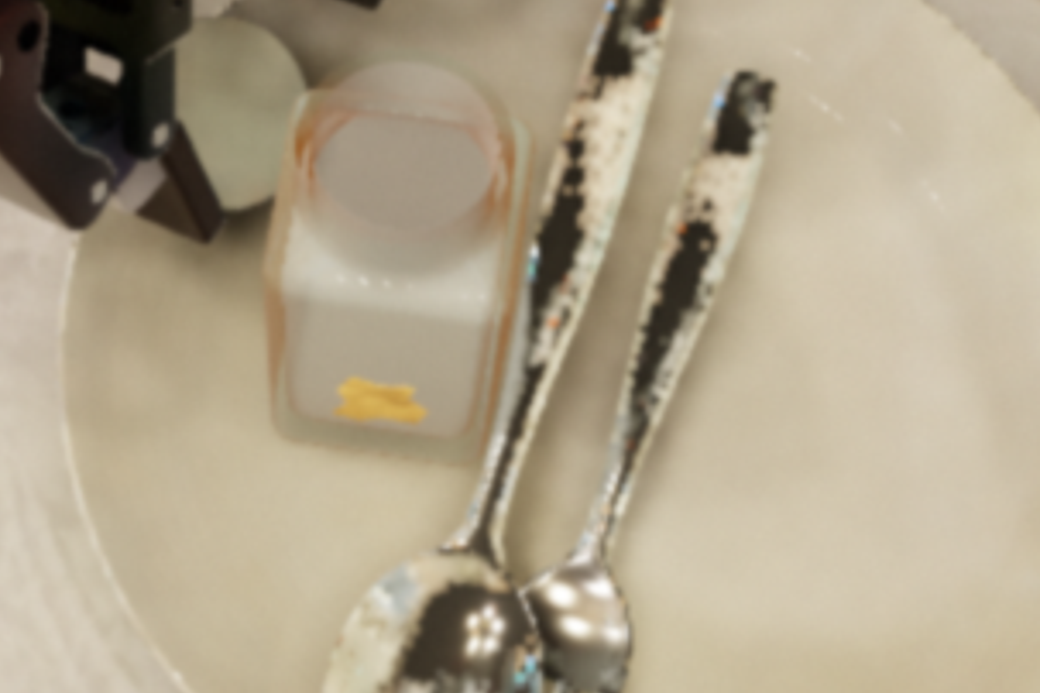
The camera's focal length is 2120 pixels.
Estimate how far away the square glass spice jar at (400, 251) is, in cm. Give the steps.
Actual size: about 4.4 cm
Edge pixels: (268, 231), (517, 269)
Size in the image = sqrt((517 - 268)^2 + (269 - 231)^2) = 252 px
Distance = focal length * actual size / size in the image = 2120 * 4.4 / 252 = 37.0 cm
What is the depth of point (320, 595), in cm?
42.9
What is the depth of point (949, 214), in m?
0.460
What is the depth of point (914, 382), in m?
0.447
